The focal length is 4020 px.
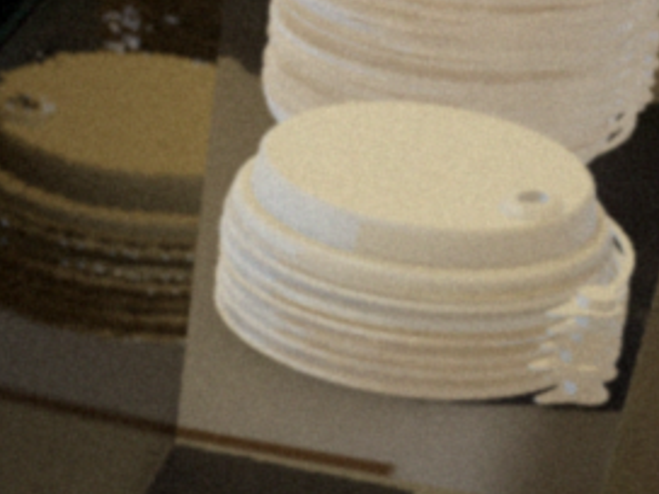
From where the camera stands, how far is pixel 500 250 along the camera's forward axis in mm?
906

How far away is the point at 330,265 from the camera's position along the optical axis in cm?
90.5

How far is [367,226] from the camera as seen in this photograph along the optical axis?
2.963ft

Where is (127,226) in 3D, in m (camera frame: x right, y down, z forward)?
(-0.039, -0.004, 0.778)

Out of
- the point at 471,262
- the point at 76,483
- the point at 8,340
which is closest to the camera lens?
the point at 8,340

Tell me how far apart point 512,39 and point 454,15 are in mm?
16

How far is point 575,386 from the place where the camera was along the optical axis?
36.12 inches

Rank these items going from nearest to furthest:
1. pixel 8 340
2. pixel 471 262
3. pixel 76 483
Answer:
pixel 8 340 < pixel 76 483 < pixel 471 262

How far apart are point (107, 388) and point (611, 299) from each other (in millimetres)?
162

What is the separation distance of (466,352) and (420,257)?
0.079 ft

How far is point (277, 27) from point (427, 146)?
94 mm

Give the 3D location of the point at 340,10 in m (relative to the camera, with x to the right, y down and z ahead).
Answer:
(0.003, -0.058, 0.994)

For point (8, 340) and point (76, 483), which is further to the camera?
point (76, 483)

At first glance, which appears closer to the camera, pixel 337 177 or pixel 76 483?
pixel 76 483

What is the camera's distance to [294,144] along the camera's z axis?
0.94 m

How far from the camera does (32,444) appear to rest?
73.1cm

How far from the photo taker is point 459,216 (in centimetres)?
90.9

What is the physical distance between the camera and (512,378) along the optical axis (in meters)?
0.92

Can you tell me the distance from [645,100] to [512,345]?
0.513ft

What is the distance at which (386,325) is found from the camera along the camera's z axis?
35.59 inches

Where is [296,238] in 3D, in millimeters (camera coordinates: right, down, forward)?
(-7, -2, 911)

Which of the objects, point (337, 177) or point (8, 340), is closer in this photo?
point (8, 340)

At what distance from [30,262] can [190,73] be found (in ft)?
0.39
